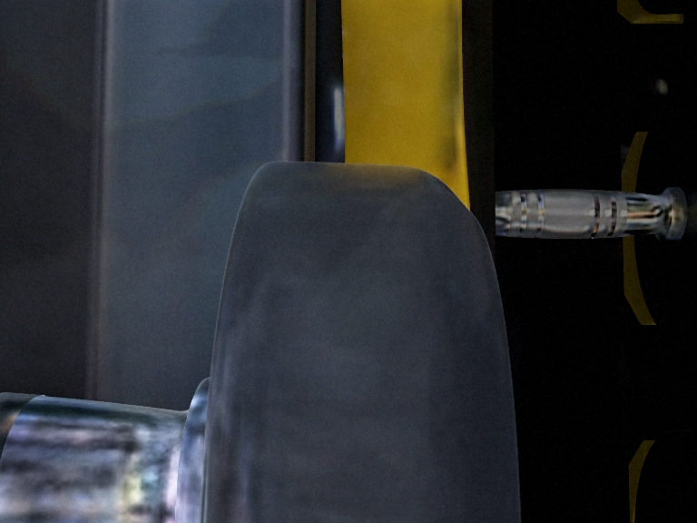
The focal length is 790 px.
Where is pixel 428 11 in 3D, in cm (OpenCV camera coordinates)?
(2.5, -7.9, 24.9)

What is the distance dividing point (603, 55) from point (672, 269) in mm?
181

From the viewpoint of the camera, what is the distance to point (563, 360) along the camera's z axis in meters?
0.59

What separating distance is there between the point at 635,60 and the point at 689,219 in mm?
198

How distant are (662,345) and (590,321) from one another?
0.08 metres

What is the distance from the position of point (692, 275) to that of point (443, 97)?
1.033 feet

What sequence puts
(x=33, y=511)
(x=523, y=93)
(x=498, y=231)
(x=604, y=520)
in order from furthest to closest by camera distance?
(x=523, y=93)
(x=604, y=520)
(x=498, y=231)
(x=33, y=511)

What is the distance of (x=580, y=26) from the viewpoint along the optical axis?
24.02 inches

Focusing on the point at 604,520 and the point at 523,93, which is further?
the point at 523,93

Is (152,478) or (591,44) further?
(591,44)

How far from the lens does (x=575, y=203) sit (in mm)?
508

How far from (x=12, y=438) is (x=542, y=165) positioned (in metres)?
0.54

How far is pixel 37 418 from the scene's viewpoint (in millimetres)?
128

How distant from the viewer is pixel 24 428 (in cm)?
12.6

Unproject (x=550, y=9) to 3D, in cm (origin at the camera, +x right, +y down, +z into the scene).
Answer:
(15.8, -19.8, 61.8)

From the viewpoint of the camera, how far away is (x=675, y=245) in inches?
20.57

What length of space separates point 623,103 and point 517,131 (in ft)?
0.33

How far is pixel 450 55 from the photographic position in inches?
9.87

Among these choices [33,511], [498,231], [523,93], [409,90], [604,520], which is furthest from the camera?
[523,93]

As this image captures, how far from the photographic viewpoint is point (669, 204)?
50.9 centimetres

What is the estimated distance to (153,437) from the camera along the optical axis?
0.13 m

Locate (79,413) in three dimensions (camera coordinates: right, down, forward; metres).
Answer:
(-0.044, 0.025, 0.130)
